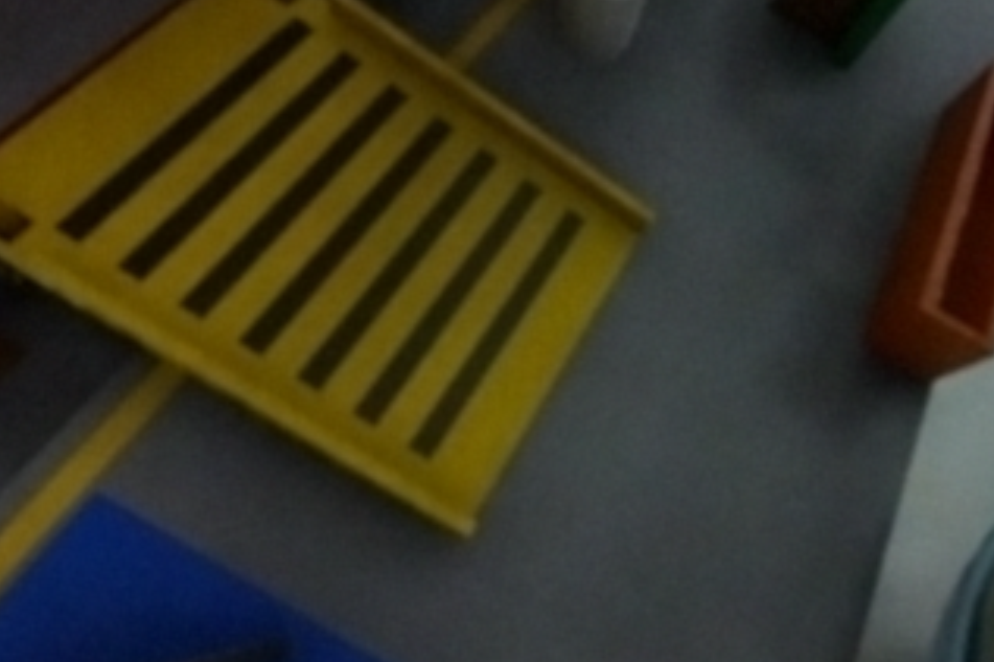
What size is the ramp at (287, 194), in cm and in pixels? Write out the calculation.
Physical span ≈ 12.4 cm
Endpoints: (91, 75), (564, 362)
Apparent span = √((564 - 91)² + (362 - 75)²) = 553 px
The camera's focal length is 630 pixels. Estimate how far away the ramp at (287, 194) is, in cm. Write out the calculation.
Distance from the camera = focal length × physical span / apparent span = 630 × 12.4 / 553 = 14.1 cm
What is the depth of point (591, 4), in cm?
18.1
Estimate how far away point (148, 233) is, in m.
0.133
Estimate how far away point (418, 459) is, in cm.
13.8
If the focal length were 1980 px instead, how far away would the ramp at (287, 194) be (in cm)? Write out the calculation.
Distance from the camera = focal length × physical span / apparent span = 1980 × 12.4 / 553 = 44.4 cm
